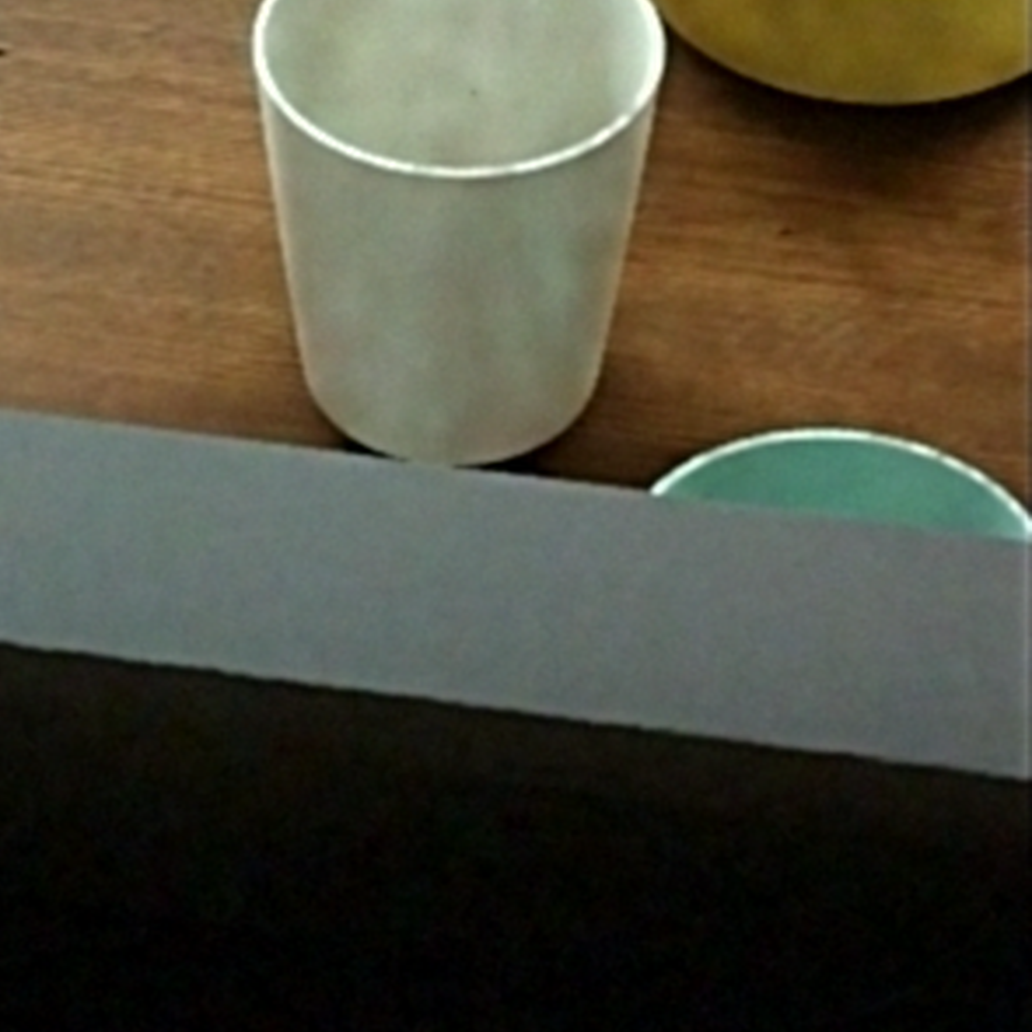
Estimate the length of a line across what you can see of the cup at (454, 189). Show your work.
True size ≈ 6.9 cm
Edge pixels: (269, 155), (629, 222)
Size in pixels = √((629 − 269)² + (222 − 155)²) = 366 px
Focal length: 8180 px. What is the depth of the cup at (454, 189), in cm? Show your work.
Distance from the camera = focal length × true size ÷ size in pixels = 8180 × 6.9 ÷ 366 = 154.2 cm
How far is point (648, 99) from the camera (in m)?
1.517
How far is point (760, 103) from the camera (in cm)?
164.6
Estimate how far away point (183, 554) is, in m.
0.980
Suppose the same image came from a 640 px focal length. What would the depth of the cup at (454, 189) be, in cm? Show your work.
Distance from the camera = focal length × true size ÷ size in pixels = 640 × 6.9 ÷ 366 = 12.1 cm
